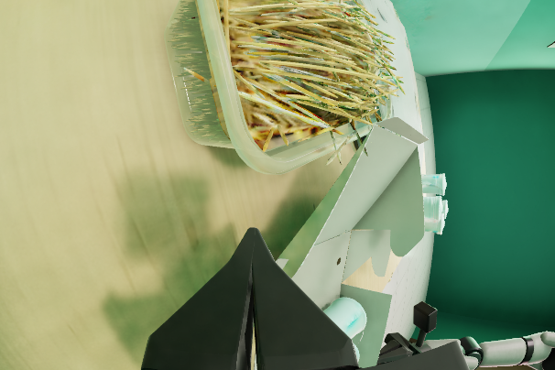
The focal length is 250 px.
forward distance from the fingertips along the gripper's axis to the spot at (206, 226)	0.034 m.
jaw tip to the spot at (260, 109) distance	0.060 m.
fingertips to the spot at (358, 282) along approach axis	0.114 m.
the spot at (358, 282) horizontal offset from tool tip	0.145 m to the right.
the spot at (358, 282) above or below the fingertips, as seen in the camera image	Below.
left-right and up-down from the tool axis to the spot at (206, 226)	0.031 m to the left, 0.023 m down.
